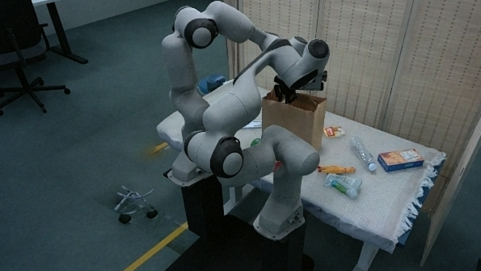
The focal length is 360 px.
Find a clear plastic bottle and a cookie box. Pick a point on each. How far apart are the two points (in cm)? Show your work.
Clear plastic bottle: at (357, 144), depth ≈ 184.2 cm
Cookie box: at (411, 161), depth ≈ 176.9 cm
Difference across the image ≈ 26.0 cm
Depth difference = 184.2 - 176.9 = 7.3 cm
Total distance = √(difference across the image² + depth difference²) = √(26.0² + 7.3²) = 27.0 cm
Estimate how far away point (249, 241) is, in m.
2.11
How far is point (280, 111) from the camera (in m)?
1.72
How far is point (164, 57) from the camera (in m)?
1.34
